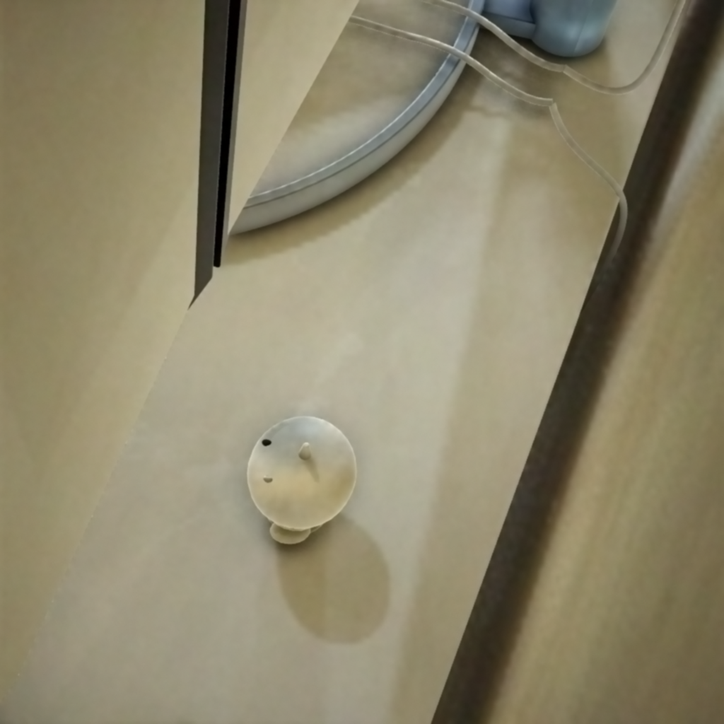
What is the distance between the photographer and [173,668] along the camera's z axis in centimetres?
55.7

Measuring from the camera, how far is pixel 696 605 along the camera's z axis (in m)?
0.285

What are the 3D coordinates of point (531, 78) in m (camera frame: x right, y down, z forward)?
(0.092, -0.154, 0.713)

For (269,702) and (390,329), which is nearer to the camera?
(269,702)

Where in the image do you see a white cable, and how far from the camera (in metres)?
(478,67), 0.685 metres

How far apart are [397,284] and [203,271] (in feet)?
0.808

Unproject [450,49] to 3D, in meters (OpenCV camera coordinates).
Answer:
(0.046, -0.162, 0.683)

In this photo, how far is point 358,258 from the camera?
653 millimetres

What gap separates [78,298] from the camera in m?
0.263

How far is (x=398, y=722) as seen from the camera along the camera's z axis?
1.823 feet

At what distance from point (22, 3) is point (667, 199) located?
55.6cm

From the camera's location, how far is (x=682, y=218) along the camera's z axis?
1.931 feet

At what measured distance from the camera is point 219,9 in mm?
303

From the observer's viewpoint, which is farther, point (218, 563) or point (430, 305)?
point (430, 305)

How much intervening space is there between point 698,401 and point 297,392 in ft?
0.897

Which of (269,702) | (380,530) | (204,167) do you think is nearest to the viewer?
(204,167)

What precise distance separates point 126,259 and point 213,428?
31.5 centimetres

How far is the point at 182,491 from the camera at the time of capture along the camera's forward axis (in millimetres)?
591
